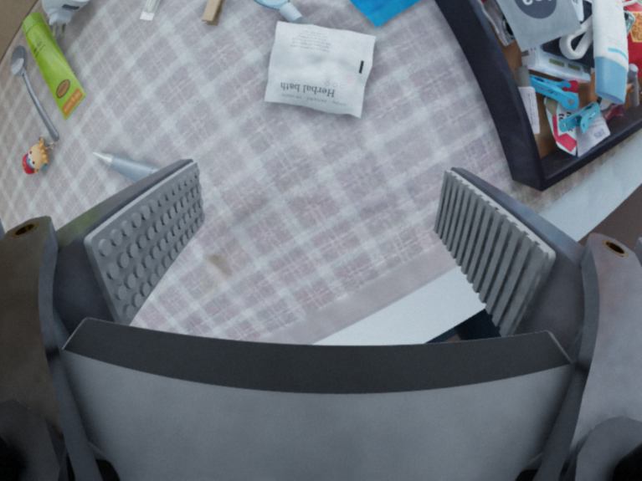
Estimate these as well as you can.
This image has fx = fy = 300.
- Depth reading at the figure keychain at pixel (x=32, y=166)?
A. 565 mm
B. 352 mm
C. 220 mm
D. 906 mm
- C. 220 mm
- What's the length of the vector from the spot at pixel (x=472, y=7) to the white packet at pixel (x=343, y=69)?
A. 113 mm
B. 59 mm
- A. 113 mm
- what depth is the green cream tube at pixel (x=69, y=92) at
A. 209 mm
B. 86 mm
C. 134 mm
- A. 209 mm
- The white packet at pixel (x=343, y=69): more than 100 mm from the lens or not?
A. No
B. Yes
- B. Yes
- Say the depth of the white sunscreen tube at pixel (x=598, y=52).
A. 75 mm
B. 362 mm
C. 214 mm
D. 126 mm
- D. 126 mm
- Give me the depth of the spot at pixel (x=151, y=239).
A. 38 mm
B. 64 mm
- B. 64 mm
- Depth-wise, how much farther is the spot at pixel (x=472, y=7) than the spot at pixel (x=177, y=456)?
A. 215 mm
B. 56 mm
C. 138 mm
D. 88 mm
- C. 138 mm
